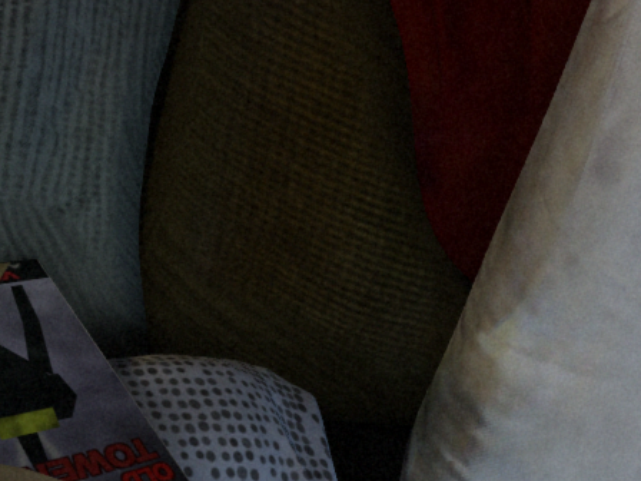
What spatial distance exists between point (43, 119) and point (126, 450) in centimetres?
15.2

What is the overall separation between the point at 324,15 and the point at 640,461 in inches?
9.27

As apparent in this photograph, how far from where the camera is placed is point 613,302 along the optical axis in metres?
0.327

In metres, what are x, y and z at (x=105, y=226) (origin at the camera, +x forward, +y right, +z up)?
(0.419, -0.112, 0.007)

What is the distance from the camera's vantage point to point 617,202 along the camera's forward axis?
30.8cm

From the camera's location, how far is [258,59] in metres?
0.397

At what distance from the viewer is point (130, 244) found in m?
0.448

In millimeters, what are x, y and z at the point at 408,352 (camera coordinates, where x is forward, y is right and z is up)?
(488, 47, -62)

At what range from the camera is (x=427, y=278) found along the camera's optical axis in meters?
0.453

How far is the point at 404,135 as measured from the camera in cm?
41.3

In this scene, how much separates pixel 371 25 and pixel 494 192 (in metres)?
0.098

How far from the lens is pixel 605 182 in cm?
30.6

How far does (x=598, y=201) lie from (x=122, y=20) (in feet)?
0.717

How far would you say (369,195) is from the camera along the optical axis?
42.6 centimetres

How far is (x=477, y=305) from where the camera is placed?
0.368 meters

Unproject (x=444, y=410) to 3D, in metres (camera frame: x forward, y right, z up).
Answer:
(0.389, 0.053, -0.074)

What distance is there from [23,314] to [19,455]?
0.083 meters

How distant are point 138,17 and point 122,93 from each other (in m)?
0.039
